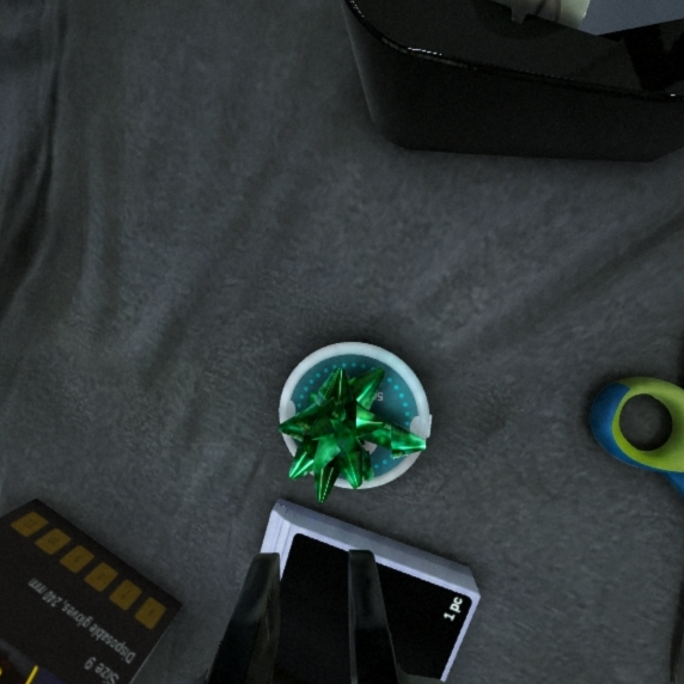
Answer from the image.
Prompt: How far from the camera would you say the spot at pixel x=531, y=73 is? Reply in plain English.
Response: The camera is 95 mm from the spot at pixel x=531, y=73.

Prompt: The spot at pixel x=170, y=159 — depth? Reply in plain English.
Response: It's roughly 162 mm from the lens.

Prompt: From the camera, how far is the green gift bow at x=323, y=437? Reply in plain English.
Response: That's 117 mm.

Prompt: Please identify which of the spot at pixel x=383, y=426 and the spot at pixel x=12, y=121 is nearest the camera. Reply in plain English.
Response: Looks like the spot at pixel x=383, y=426.

